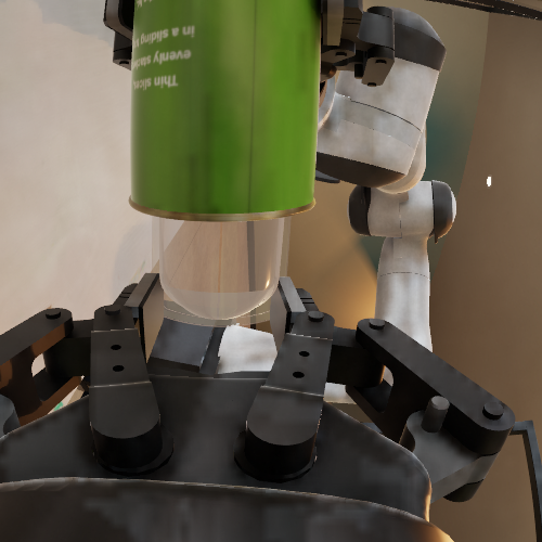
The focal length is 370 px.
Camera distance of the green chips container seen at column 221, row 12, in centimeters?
That's 8.3 centimeters.
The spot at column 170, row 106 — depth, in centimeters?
It's roughly 9.4 centimeters from the lens.
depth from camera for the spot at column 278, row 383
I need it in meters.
It's 0.074 meters away.
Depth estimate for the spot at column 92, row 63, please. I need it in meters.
0.257 meters from the camera.
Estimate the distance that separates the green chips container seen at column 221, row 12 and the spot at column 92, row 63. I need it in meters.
Just about 0.247 meters.
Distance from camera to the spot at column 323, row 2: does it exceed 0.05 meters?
yes
